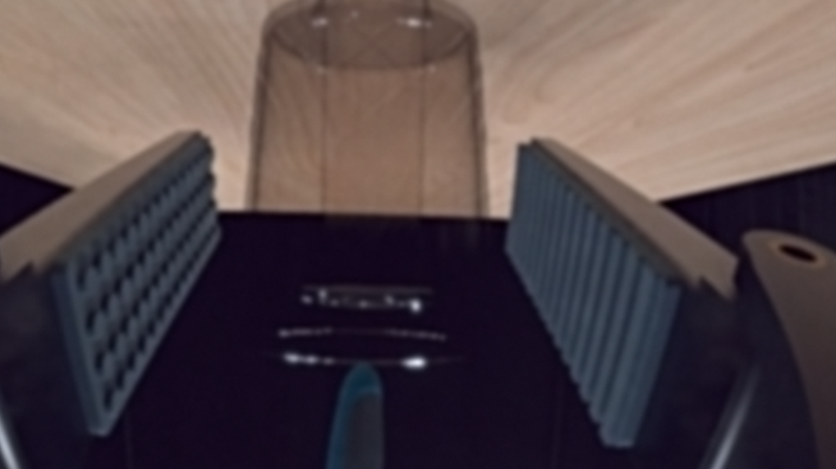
### In the tool frame, what's the up/down move from the current aim to the surface at x=505, y=89, in centimeters?
0.4 cm up

### What's the remaining forward stroke to the surface at x=505, y=89, in centimeters?
Approximately 13.7 cm

### Which way should I jog the tool to line it up with the surface at x=505, y=89, left or right?
Right

